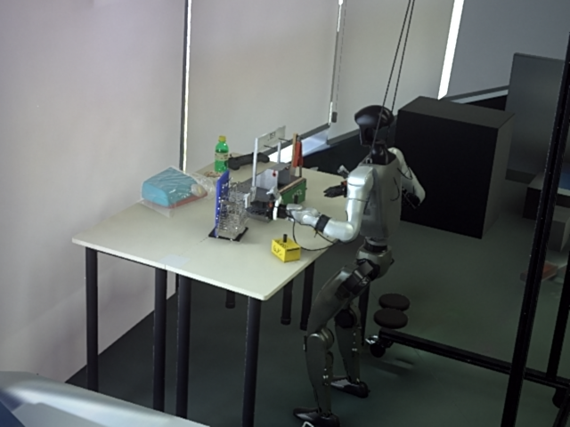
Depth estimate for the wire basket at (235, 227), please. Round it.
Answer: 12 ft
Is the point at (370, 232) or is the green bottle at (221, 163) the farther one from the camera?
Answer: The green bottle at (221, 163)
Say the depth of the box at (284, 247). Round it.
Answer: 11 ft
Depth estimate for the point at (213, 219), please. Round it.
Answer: 12 ft
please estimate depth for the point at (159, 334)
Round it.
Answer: 12 ft
